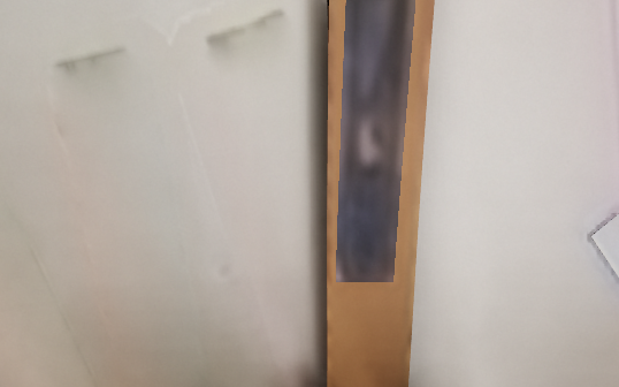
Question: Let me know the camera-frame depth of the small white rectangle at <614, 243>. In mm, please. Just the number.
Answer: 99

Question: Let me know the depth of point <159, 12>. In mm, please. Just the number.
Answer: 91

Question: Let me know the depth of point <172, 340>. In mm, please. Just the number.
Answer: 114

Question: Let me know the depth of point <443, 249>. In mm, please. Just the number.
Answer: 103

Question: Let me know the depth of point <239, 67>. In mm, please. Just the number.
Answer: 94

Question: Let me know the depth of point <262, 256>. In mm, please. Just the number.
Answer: 106

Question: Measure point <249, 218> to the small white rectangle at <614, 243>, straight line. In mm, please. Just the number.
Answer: 80

